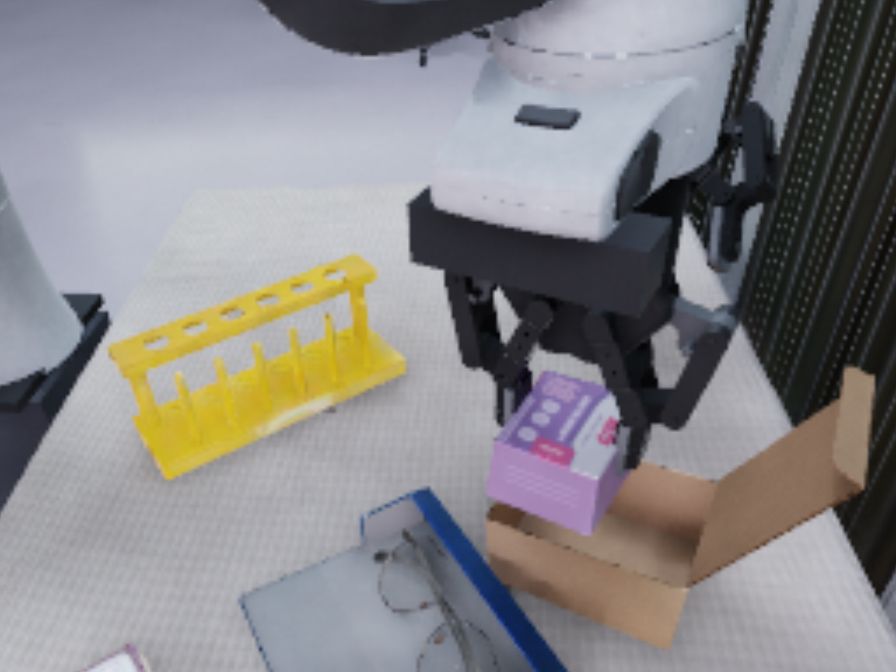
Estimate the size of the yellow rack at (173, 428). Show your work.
Physical span ~ 20.5 cm
Opposite edges: (136, 413), (367, 326)
Span in the image = sqrt((367 - 136)**2 + (413 - 326)**2) = 247 px
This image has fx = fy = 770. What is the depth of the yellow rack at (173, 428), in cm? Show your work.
Depth = focal length * physical span / span in the image = 770 * 20.5 / 247 = 63.9 cm
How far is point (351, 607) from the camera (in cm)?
47.8
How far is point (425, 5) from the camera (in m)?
0.219
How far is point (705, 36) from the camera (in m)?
0.252
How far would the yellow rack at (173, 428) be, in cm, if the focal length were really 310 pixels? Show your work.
Depth = focal length * physical span / span in the image = 310 * 20.5 / 247 = 25.7 cm
